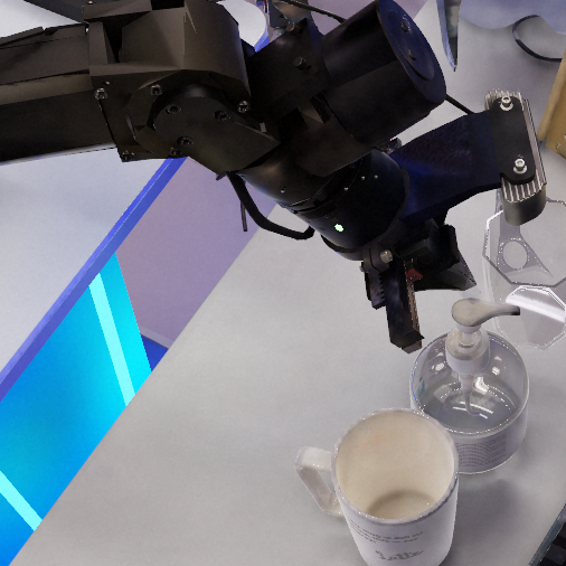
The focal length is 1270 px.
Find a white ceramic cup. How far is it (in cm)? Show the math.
Location: (376, 486)
Opposite edges: (346, 523), (456, 448)
Size in the image = √((456 - 346)² + (523 - 448)²) = 133 px
True size ≈ 8.9 cm
Distance = focal length × true size / size in the image = 1270 × 8.9 / 133 = 85.0 cm
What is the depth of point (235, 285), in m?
1.037
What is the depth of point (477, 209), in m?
1.061
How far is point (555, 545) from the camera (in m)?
0.878
